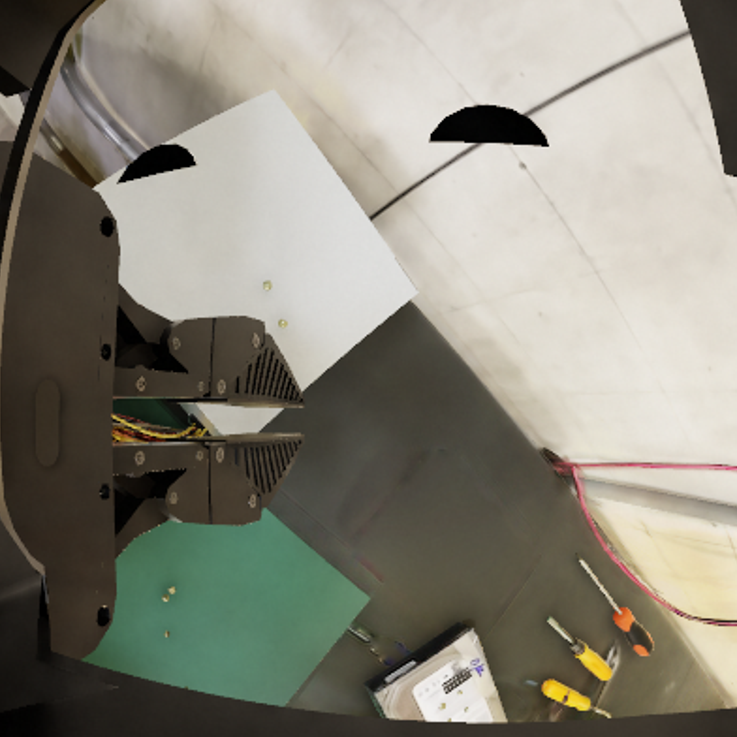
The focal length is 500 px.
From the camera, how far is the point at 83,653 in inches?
2.59

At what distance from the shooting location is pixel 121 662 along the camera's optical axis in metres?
0.253

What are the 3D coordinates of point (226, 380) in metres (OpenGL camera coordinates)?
(-0.044, -0.003, -0.152)

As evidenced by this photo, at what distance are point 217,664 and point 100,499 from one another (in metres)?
0.271

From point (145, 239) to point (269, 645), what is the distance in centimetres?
26.3

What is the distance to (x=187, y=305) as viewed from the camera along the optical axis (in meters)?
0.227

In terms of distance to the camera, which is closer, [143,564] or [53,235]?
[53,235]

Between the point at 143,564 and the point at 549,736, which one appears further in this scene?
the point at 143,564

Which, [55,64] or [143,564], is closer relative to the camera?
[55,64]

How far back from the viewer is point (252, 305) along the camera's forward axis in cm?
24.1

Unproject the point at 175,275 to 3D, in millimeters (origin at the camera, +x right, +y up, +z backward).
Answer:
(-93, 46, -226)

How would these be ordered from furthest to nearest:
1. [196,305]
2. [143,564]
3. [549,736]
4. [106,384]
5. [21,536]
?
1. [143,564]
2. [196,305]
3. [106,384]
4. [21,536]
5. [549,736]

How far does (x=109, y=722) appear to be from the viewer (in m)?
0.014

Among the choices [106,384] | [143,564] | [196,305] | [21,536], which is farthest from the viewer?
[143,564]

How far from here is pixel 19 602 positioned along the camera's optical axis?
0.061ft

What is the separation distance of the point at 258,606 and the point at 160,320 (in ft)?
0.800

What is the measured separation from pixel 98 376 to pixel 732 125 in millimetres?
90

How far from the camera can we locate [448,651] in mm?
335

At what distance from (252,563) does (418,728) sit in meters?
0.318

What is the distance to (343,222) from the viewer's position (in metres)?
0.267

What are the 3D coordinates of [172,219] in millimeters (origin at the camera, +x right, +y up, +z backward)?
(-97, 75, -226)

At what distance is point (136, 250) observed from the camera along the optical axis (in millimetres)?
218

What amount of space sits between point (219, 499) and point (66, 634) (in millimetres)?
81
